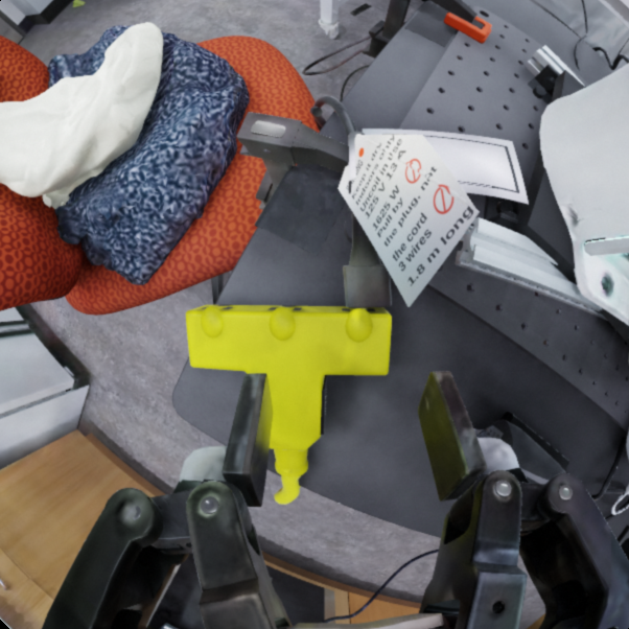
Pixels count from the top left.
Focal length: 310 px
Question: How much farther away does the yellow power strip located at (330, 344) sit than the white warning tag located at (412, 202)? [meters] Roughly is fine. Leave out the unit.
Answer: 0.04

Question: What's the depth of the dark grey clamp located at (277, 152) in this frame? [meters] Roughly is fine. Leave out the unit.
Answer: 0.15

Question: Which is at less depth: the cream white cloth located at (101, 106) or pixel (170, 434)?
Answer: cream white cloth located at (101, 106)

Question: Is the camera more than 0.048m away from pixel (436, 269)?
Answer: yes

